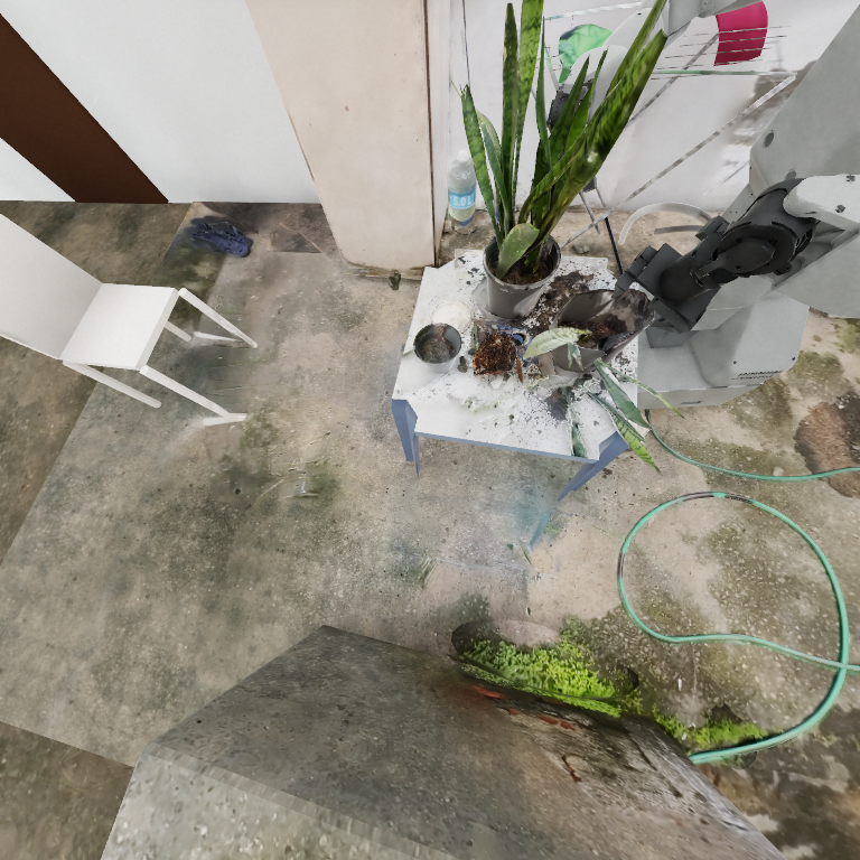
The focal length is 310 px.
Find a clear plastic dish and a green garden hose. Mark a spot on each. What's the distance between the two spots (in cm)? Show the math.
Clear plastic dish: at (452, 308), depth ≈ 96.3 cm
Green garden hose: at (754, 748), depth ≈ 100.7 cm
Offset across the image ≈ 174.1 cm
Depth offset = 100.7 - 96.3 = 4.4 cm
Total distance = sqrt(offset across the image^2 + depth offset^2) = sqrt(174.1^2 + 4.4^2) = 174.2 cm
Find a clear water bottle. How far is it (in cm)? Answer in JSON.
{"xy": [458, 176], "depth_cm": 157.2}
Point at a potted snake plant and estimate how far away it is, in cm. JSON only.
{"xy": [607, 125], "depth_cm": 43.8}
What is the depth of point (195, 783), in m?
0.528
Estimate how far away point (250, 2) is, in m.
0.837
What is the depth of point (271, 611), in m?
1.291
